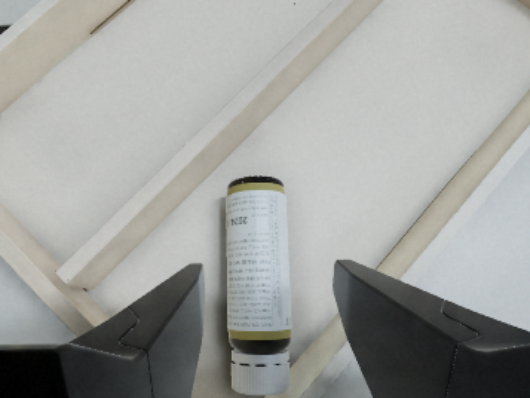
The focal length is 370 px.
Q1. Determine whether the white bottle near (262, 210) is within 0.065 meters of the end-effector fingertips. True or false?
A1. true

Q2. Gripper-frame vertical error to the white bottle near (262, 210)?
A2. up by 0.011 meters

